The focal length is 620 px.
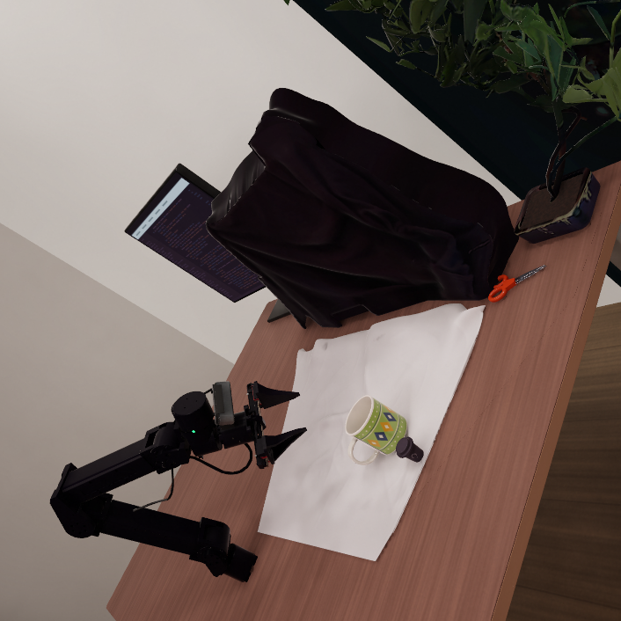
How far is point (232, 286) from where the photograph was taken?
7.060ft

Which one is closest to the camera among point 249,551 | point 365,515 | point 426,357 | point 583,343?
point 583,343

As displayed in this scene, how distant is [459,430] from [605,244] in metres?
0.377

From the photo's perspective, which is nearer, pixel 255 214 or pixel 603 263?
pixel 603 263

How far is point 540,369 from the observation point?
0.935 metres

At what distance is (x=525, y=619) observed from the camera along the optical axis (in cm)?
159.2

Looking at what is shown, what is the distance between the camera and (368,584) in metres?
0.994

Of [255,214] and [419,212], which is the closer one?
[419,212]

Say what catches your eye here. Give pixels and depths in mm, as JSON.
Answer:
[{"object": "coffee cup", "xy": [374, 420], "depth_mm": 1092}, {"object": "dark cloth", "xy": [323, 253], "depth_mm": 1390}]

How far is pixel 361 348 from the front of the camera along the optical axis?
143.9 cm

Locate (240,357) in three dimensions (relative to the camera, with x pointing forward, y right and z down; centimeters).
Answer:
(220.2, -24.6, 16.5)

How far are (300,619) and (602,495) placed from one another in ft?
3.024

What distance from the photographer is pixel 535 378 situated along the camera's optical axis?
0.935 metres

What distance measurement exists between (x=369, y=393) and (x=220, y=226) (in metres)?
0.530

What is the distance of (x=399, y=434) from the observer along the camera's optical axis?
3.641 ft

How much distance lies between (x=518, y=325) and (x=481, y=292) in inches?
5.16

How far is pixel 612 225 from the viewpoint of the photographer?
38.98 inches

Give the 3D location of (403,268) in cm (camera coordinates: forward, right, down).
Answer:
(127.9, 19.2, -8.7)
